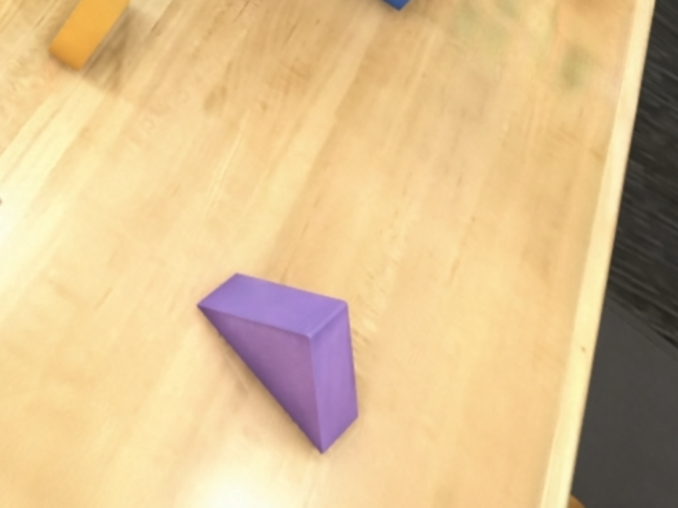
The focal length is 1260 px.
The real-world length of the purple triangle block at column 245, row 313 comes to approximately 3.7 inches.
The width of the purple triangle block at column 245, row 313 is 2.5 inches.
